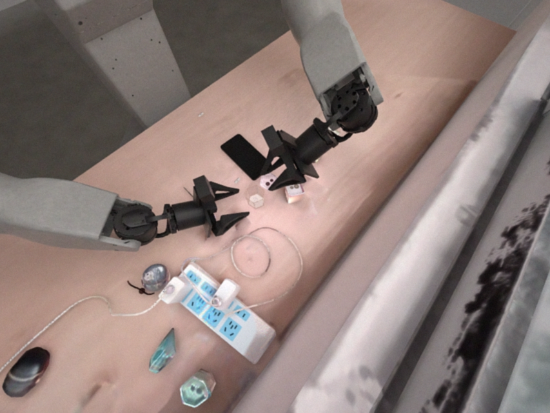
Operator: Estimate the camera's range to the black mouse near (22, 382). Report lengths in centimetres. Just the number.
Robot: 39.1
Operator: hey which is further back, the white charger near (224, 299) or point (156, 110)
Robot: point (156, 110)
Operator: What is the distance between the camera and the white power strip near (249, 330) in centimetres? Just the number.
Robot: 41.2
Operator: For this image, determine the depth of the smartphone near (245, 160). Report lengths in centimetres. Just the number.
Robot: 58.0
